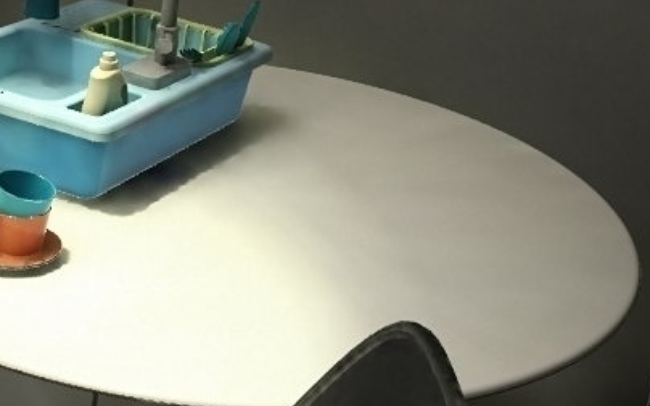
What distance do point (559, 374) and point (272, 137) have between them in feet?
2.917

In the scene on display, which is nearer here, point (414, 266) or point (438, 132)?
point (414, 266)

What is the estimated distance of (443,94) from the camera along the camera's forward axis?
93.16 inches

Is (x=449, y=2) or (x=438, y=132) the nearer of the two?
(x=438, y=132)

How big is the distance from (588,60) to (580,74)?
0.086ft

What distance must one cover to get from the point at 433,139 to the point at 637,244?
624mm

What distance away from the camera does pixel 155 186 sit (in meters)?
1.638

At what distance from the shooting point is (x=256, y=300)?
141.8 centimetres

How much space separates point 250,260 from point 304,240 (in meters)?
0.082

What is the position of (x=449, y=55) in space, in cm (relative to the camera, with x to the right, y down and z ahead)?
(19.6, -23.1, 234.1)

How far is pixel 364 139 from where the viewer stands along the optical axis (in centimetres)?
185.8

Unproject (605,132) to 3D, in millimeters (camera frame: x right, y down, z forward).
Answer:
(438, -109, 2326)

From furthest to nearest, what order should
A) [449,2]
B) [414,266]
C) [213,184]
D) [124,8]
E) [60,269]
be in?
[449,2] > [124,8] > [213,184] > [414,266] > [60,269]

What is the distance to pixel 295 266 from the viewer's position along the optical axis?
1.497 meters

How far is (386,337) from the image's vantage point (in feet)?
3.782

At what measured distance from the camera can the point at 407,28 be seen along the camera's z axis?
7.682 feet

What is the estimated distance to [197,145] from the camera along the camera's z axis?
1.764m

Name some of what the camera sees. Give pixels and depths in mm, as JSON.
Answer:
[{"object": "yellow green dish rack", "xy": [103, 21], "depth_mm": 1811}, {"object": "blue toy sink", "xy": [21, 66], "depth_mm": 1778}, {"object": "blue cup", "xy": [49, 7], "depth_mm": 1705}]
